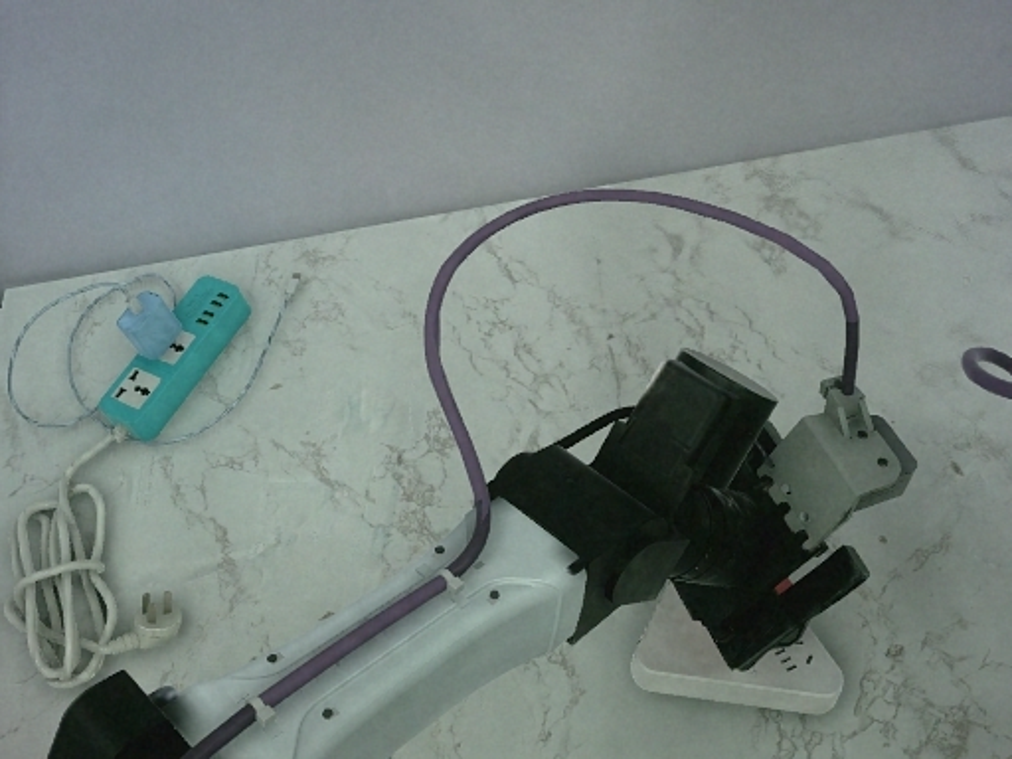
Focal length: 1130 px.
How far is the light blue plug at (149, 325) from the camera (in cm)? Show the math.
Physical size ≈ 4.2 cm
Edges: (132, 343), (167, 308)
Apparent size = √((167 - 132)² + (343 - 308)²) = 49 px
Distance from the camera = focal length · physical size / apparent size = 1130 · 4.2 / 49 = 96.9 cm
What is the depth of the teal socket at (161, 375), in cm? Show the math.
Physical size ≈ 17.2 cm
Edges: (113, 436), (235, 284)
Apparent size = √((235 - 113)² + (436 - 284)²) = 195 px
Distance from the camera = focal length · physical size / apparent size = 1130 · 17.2 / 195 = 99.7 cm
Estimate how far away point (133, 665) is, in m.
0.865
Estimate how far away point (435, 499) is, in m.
0.899
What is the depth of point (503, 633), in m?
0.475
